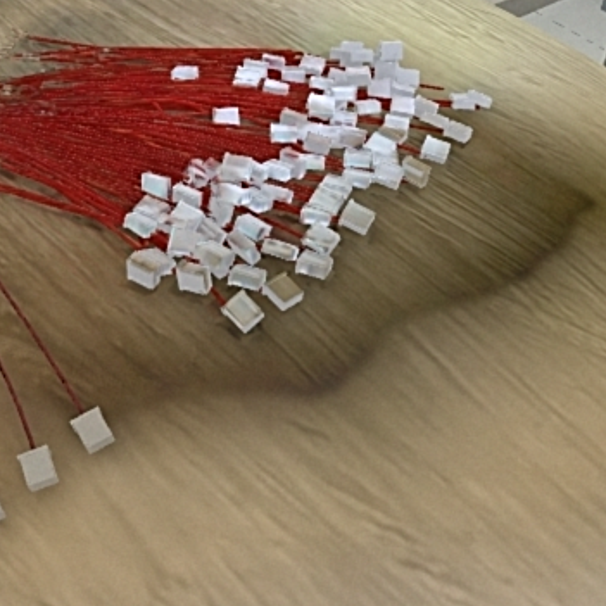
> Which one is more in the foreground, the point at [183, 171] or the point at [394, 71]?
The point at [183, 171].
> Tell me the distance from the camera to the point at [106, 202]. (in cm)
20.6 cm.
> So how far away from us is the point at [28, 116] in this picture (cm)?
22.9 cm.
> In this picture, how far from the camera is the point at [87, 45] (cm)?
26.6 cm.
> distance camera the point at [363, 97]
(in cm)
25.1 cm.
> How far is the point at [246, 99] from where the picture was taken (cm)?
24.0 cm.
